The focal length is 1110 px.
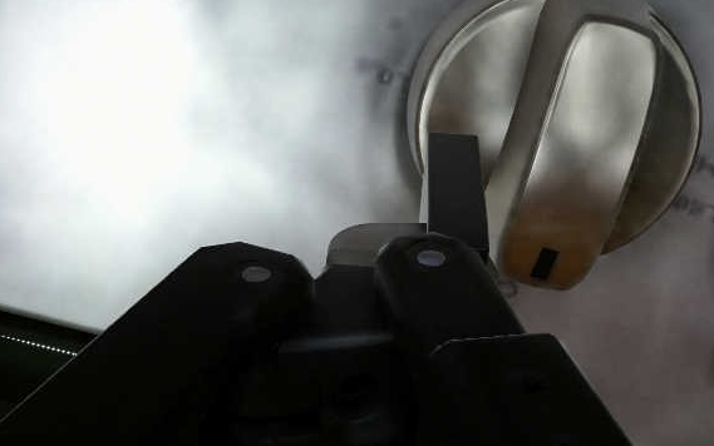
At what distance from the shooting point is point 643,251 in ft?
0.70

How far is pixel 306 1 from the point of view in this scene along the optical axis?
19.9 cm

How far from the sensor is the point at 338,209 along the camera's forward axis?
0.21 m

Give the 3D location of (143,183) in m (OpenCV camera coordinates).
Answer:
(-0.040, -0.007, 0.210)

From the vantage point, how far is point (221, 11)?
0.655 feet

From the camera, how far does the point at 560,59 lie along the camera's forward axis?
165 mm

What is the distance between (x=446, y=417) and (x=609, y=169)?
82mm

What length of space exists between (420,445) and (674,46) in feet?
0.35

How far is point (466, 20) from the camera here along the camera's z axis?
18.4 centimetres

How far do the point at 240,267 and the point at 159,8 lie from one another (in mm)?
98

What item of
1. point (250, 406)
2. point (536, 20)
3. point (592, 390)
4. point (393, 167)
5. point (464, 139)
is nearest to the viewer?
point (592, 390)

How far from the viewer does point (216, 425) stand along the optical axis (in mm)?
121

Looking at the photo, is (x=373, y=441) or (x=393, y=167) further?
(x=393, y=167)

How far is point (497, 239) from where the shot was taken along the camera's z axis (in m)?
0.18

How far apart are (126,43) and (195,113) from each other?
17mm

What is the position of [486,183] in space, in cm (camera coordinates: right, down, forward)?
(2.2, -0.7, 18.9)

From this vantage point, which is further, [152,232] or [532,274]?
[152,232]
